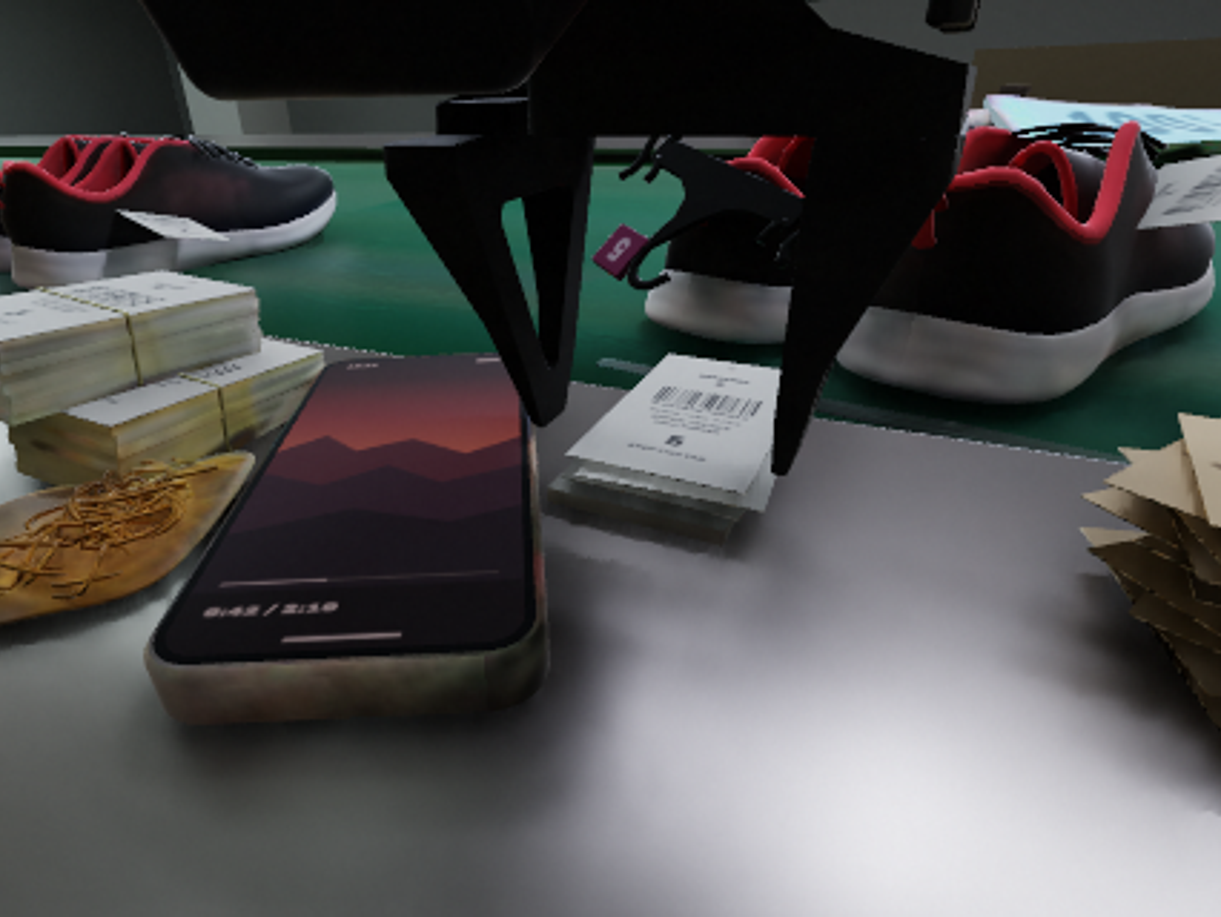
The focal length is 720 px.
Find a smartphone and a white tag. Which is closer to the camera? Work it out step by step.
Smartphone: at (437, 563), depth ≈ 14.2 cm
White tag: at (657, 428), depth ≈ 19.6 cm
Depths: 14.2 < 19.6
Answer: smartphone
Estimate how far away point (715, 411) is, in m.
0.204
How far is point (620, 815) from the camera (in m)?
0.109
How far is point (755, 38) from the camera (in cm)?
11.1
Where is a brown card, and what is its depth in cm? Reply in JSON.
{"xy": [1179, 623], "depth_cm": 12.5}
